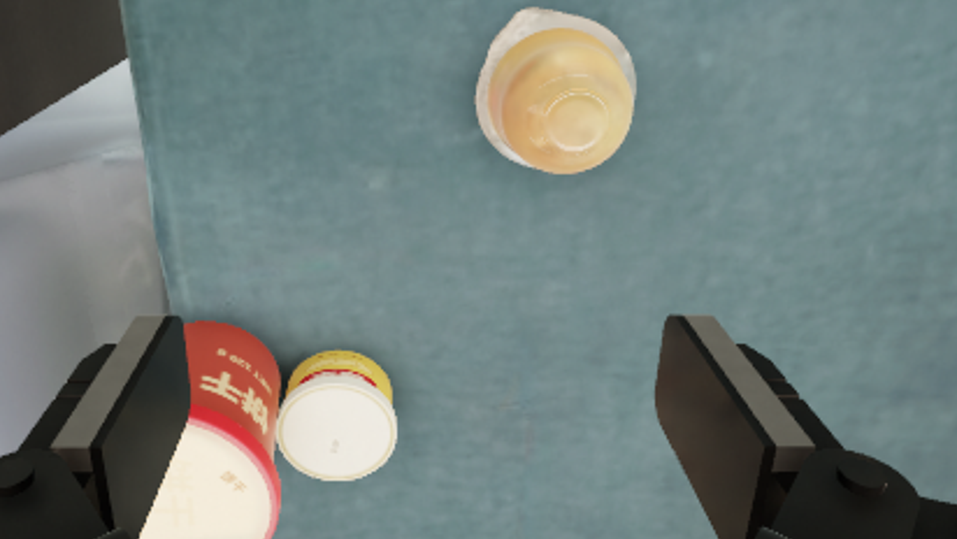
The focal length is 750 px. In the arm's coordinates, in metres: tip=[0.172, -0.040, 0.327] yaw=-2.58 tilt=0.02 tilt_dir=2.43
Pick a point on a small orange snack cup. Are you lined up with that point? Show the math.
Small orange snack cup: at (558, 80)
Where the gripper would land: (403, 45)
Offset right in the image ≈ 0.077 m
Offset up in the image ≈ -0.008 m
Image right, in the arm's axes = (cos(yaw), sin(yaw)) = (cos(-2.58), sin(-2.58)) = (-0.846, -0.533)
Image up, in the arm's axes = (-sin(yaw), cos(yaw)) = (0.533, -0.846)
Move = offset right * image right + offset up * image up = 0.077 * (-0.846, -0.533) + (-0.008) * (0.533, -0.846) = (-0.069, -0.034) m
New position = tip + move = (0.172, -0.040) + (-0.069, -0.034) = (0.103, -0.074) m
Distance to move = sqrt((-0.069)^2 + (-0.034)^2) = 0.077 m
Lined up (within 0.02 m)? 0.077 >= 0.02, so no
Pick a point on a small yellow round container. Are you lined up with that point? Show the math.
Small yellow round container: at (356, 370)
Where the gripper would land: (403, 45)
Offset right in the image ≈ -0.029 m
Offset up in the image ≈ -0.202 m
Image right, in the arm's axes = (cos(yaw), sin(yaw)) = (cos(-2.58), sin(-2.58)) = (-0.846, -0.533)
Image up, in the arm's axes = (-sin(yaw), cos(yaw)) = (0.533, -0.846)
Move = offset right * image right + offset up * image up = -0.029 * (-0.846, -0.533) + (-0.202) * (0.533, -0.846) = (-0.083, 0.186) m
New position = tip + move = (0.172, -0.040) + (-0.083, 0.186) = (0.089, 0.146) m
Distance to move = sqrt((-0.083)^2 + 0.186^2) = 0.204 m
Lined up (within 0.02 m)? 0.204 >= 0.02, so no
